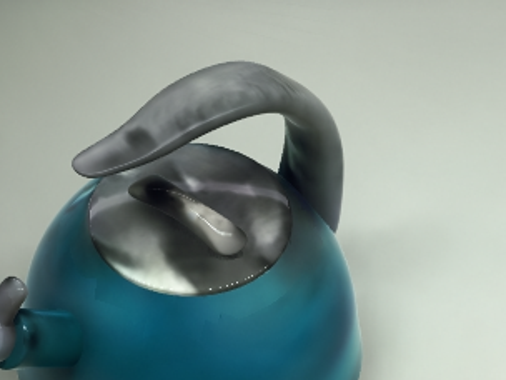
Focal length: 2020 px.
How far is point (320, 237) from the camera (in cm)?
70.5
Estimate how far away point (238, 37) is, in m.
0.858
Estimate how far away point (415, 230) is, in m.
0.794
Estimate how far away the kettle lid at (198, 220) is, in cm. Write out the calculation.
Real size ≈ 6.8 cm
Opposite edges: (102, 259), (282, 187)
Size in the image = √((282 - 102)² + (259 - 187)²) = 194 px
Distance = focal length · real size / size in the image = 2020 · 6.8 / 194 = 70.8 cm
